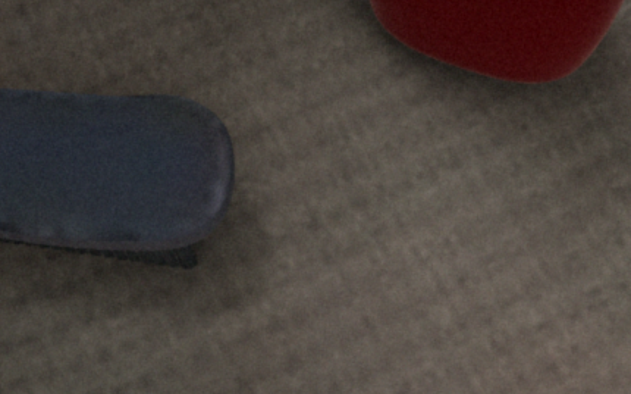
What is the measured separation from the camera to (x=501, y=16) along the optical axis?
26.2 cm

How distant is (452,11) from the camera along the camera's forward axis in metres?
0.268

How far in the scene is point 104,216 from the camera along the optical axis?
250 mm

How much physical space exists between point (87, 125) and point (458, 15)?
0.104 metres

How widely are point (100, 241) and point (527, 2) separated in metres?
0.125

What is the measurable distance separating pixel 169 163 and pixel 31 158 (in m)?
0.037

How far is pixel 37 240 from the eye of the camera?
0.254m

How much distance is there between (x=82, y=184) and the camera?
0.254 m

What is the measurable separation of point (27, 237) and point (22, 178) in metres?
0.015

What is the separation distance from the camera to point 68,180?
0.255 meters

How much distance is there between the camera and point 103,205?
251 mm

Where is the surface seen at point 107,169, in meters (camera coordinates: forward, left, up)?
(0.255, 0.054, 0.007)

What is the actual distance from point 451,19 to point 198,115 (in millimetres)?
74

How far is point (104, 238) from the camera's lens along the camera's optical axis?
0.249 meters

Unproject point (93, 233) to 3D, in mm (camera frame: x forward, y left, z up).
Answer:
(249, 57, -9)

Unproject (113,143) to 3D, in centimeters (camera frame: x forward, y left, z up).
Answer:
(25.7, 5.3, 1.4)

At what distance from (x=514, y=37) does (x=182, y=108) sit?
0.092 meters

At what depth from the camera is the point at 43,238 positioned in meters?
0.252
